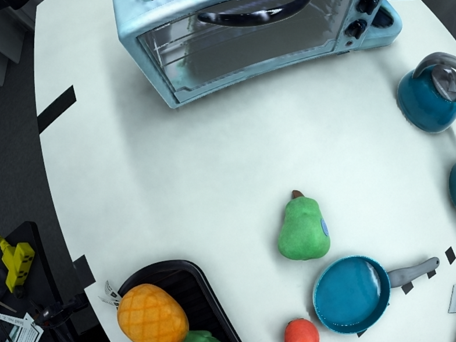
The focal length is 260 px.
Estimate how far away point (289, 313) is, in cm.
35.0
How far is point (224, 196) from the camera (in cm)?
36.8
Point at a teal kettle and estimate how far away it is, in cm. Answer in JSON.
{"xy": [423, 98], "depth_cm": 32.3}
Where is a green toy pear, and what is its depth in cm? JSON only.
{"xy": [309, 242], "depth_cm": 29.8}
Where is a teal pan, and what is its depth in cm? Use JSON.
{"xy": [362, 289], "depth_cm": 34.7}
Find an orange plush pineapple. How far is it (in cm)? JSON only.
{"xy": [141, 318], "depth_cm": 27.3}
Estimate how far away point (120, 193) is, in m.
0.373
